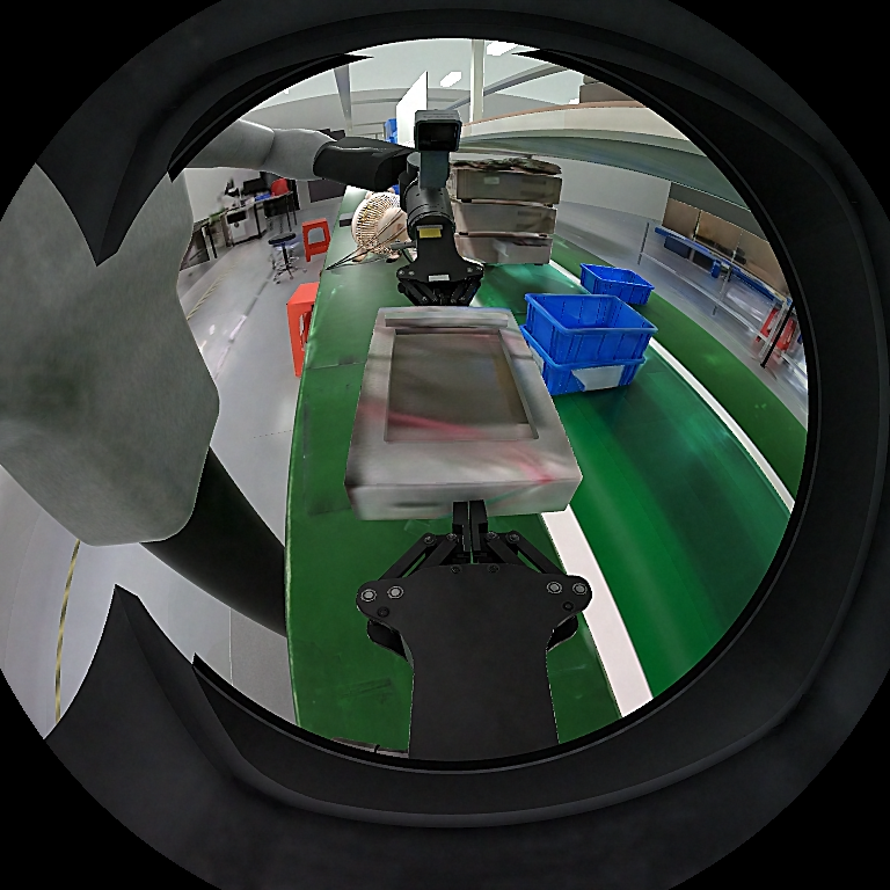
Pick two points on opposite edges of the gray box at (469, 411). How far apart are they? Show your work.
True span ≈ 12.1 cm
Opposite edges: (355, 414), (556, 409)
Apparent span = sqrt((556 - 355)^2 + (414 - 409)^2) = 201 px
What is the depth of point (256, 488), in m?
1.307
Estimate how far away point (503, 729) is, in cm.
7.2
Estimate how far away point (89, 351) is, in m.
0.101
